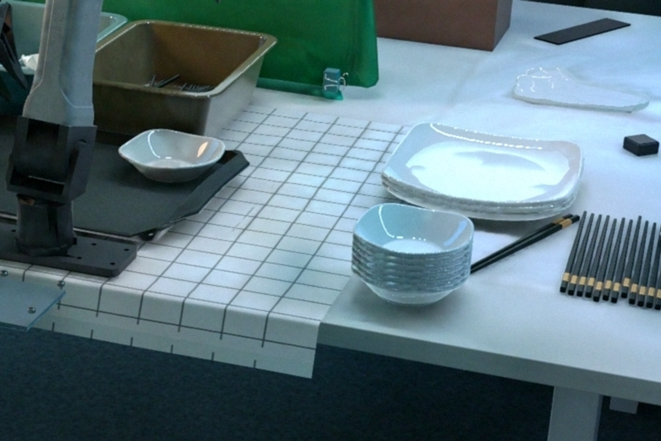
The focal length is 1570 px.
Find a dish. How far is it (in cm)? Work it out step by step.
Location: (379, 230)
Edge pixels: (355, 223), (470, 242)
Span in the image = √((470 − 355)² + (242 − 223)²) = 117 px
Physical span ≈ 12.7 cm
Distance from the camera = focal length × physical span ÷ span in the image = 1570 × 12.7 ÷ 117 = 170.4 cm
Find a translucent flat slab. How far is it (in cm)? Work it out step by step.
Location: (537, 85)
Edge pixels: (516, 81), (649, 97)
Span in the image = √((649 − 516)² + (97 − 81)²) = 134 px
Physical span ≈ 19.9 cm
Distance from the camera = focal length × physical span ÷ span in the image = 1570 × 19.9 ÷ 134 = 233.2 cm
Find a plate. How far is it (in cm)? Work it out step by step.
Location: (549, 180)
Edge pixels: (390, 154), (579, 180)
Span in the image = √((579 − 390)² + (180 − 154)²) = 191 px
Physical span ≈ 24.1 cm
Distance from the camera = focal length × physical span ÷ span in the image = 1570 × 24.1 ÷ 191 = 198.1 cm
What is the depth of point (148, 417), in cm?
292.9
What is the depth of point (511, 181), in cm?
198.3
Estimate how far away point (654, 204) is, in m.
1.996
